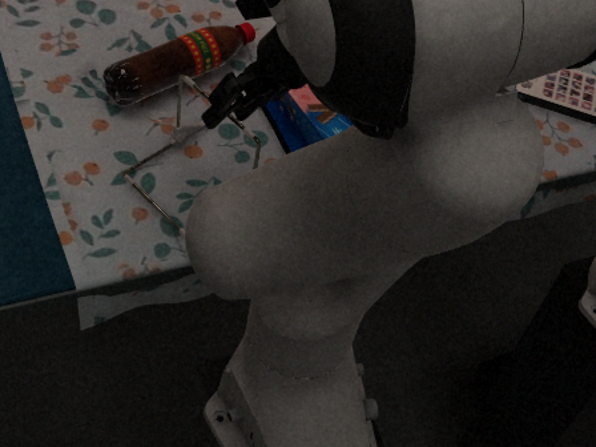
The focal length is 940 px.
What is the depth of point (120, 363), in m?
1.861
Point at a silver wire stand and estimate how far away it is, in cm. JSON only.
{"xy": [178, 131], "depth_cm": 129.1}
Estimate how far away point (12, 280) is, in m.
1.137
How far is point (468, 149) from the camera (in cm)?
54.7
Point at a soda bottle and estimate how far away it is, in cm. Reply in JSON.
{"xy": [123, 79], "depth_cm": 130.6}
